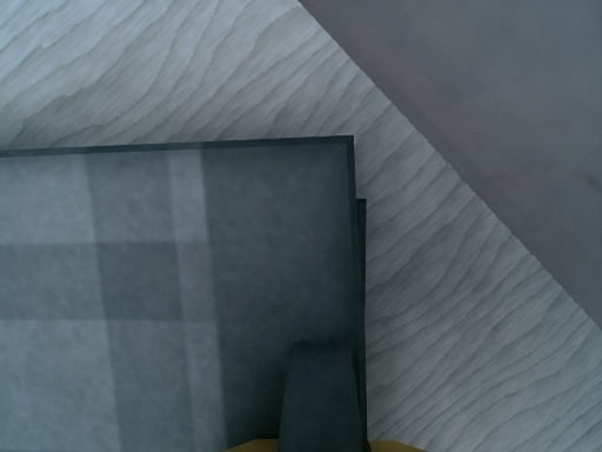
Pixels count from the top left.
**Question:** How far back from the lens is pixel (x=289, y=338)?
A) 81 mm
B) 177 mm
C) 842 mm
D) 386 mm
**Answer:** A

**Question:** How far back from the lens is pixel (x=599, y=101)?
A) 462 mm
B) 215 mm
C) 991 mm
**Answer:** B

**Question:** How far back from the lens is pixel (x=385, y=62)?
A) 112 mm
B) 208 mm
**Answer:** B

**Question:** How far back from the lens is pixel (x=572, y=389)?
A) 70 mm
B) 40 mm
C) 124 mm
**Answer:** C

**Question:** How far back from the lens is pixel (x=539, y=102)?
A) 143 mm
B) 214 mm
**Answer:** B

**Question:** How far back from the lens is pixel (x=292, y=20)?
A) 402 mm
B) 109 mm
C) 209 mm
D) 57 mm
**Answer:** B

